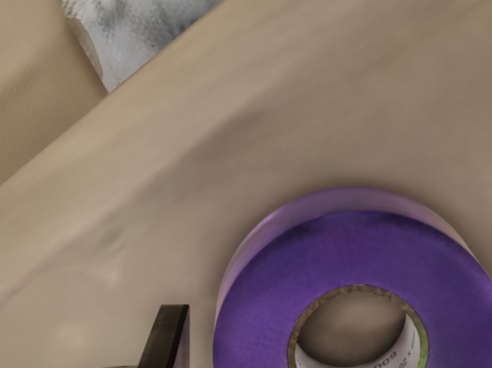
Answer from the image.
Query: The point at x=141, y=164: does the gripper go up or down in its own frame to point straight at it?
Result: Up
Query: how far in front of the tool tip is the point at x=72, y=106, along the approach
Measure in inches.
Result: Approximately 6.2 in
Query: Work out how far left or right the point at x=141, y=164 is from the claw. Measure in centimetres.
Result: Left by 5.6 cm
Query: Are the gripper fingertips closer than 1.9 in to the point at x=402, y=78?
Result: No
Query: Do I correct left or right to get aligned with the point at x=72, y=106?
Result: Left
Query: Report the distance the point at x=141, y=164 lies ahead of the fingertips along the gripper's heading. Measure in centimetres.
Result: Approximately 0.5 cm
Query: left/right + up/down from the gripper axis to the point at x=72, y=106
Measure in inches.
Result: Left by 4.6 in / up by 1.4 in
